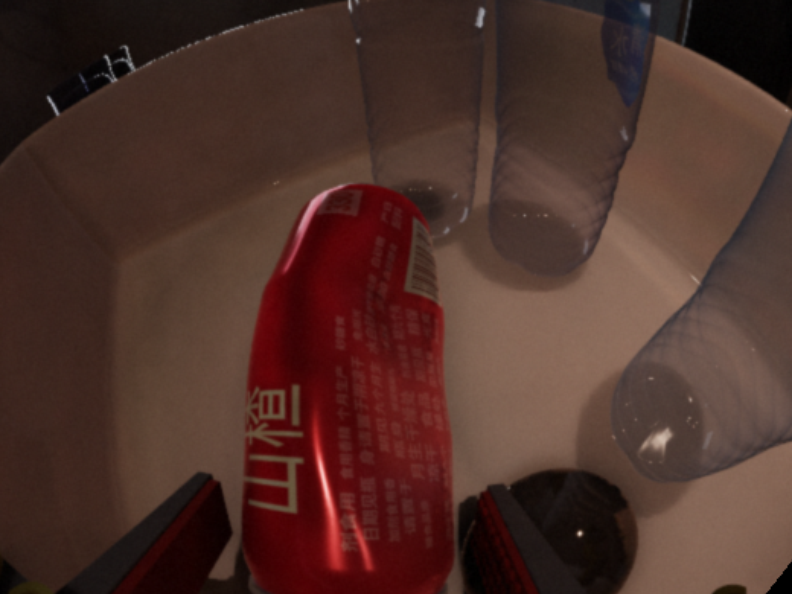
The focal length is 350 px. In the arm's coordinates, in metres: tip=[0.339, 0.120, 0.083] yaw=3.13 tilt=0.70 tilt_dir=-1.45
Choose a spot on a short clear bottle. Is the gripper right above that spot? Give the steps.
Short clear bottle: pixel (401, 0)
Going straight down, the gripper lands at: (360, 510)
Offset right in the image ≈ 0.027 m
Offset up in the image ≈ 0.125 m
Image right, in the arm's axes = (cos(yaw), sin(yaw)) = (cos(3.13), sin(3.13)) = (-1.000, 0.012)
Image up, in the arm's axes = (-sin(yaw), cos(yaw)) = (-0.012, -1.000)
Move = offset right * image right + offset up * image up = 0.027 * (-1.000, 0.012) + 0.125 * (-0.012, -1.000) = (-0.029, -0.125) m
New position = tip + move = (0.339, 0.120) + (-0.029, -0.125) = (0.310, -0.005) m
Length of the move = sqrt((-0.029)^2 + (-0.125)^2) = 0.128 m
Lined up (within 0.02 m)? 0.128 >= 0.02, so no
